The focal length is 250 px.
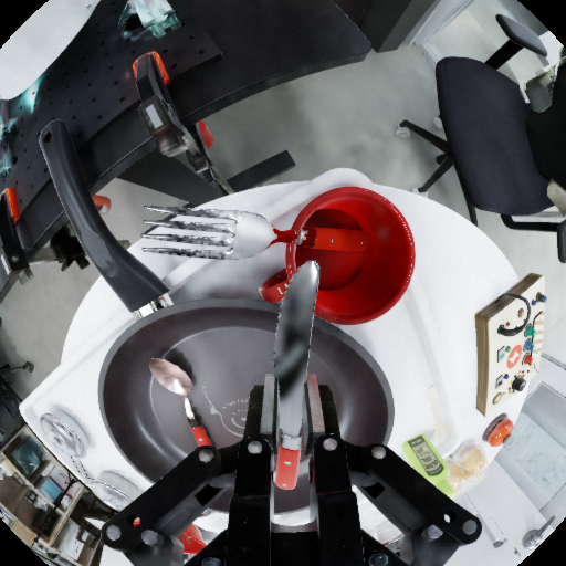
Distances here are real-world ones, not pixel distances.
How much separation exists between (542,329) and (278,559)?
462 millimetres

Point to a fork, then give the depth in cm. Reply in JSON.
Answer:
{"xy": [245, 236], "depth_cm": 12.2}

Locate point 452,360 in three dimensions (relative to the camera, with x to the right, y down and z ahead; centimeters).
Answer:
(22.7, 10.4, 27.5)

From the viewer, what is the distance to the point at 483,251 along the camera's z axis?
24.8 cm

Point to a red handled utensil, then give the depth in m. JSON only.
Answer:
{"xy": [158, 366], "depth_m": 0.225}

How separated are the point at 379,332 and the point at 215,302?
0.174 metres

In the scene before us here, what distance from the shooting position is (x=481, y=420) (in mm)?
311

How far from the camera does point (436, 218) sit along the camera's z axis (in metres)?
0.238

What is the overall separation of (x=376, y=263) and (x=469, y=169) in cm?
58.0

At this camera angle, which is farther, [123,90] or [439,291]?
[439,291]

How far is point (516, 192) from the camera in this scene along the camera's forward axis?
49.7cm

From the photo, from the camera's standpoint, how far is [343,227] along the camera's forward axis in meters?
0.228

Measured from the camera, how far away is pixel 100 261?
0.510 ft

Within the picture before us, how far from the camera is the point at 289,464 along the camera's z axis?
0.145 metres

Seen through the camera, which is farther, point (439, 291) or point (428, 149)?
point (428, 149)

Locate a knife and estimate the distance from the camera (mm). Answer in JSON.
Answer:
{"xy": [290, 349], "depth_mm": 107}

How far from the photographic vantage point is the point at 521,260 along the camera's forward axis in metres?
1.035

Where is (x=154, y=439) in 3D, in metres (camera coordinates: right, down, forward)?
(-0.167, 0.203, 0.255)

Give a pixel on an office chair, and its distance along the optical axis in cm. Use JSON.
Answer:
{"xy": [498, 139], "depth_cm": 46.9}

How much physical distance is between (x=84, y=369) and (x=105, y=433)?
117 mm

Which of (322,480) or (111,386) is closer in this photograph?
(322,480)
